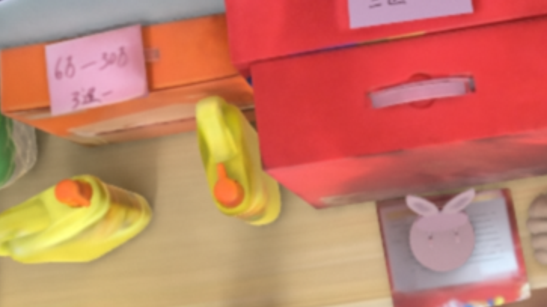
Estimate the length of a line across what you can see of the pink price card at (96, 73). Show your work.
Real size ~ 9.1 cm
Opposite edges: (89, 36), (103, 105)
Apparent size = sqrt((103 - 89)**2 + (105 - 36)**2) = 70 px
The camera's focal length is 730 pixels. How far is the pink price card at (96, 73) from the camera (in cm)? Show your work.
Distance from the camera = focal length * real size / apparent size = 730 * 9.1 / 70 = 94.9 cm
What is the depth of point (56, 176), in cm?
115.0
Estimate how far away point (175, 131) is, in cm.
113.5
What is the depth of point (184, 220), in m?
1.12
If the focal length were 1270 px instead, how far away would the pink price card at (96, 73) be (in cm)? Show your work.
Distance from the camera = focal length * real size / apparent size = 1270 * 9.1 / 70 = 165.1 cm
